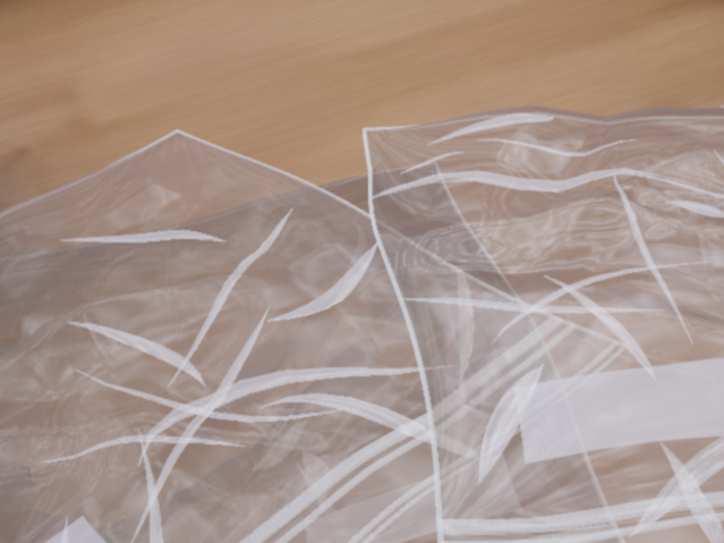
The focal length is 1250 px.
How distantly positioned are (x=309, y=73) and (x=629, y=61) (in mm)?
100

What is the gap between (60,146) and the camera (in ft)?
1.263

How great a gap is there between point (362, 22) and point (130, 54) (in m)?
0.080

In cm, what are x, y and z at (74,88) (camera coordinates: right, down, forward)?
(-9.5, -6.0, 41.5)

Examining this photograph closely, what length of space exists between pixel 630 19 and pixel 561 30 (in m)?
0.022

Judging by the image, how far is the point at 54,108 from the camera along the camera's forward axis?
406 mm

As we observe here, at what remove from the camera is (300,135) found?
37.1cm

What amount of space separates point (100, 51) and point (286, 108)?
0.088 m

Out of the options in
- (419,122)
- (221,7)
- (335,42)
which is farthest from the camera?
(221,7)

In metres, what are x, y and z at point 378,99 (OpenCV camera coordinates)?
(0.005, -0.052, 0.382)

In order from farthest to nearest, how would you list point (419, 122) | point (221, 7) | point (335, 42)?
1. point (221, 7)
2. point (335, 42)
3. point (419, 122)

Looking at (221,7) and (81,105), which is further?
(221,7)

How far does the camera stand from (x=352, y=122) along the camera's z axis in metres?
0.373

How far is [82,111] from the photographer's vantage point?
40.2 centimetres

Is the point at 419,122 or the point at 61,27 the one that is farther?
the point at 61,27

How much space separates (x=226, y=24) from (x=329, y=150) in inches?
3.98

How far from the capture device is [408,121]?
369mm

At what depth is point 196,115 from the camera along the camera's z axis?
1.278 feet

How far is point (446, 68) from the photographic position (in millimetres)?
392

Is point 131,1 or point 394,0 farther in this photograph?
point 131,1

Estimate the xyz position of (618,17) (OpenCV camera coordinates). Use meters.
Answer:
(0.083, -0.082, 0.404)

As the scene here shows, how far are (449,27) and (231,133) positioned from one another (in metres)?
0.087

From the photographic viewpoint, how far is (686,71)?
370 millimetres
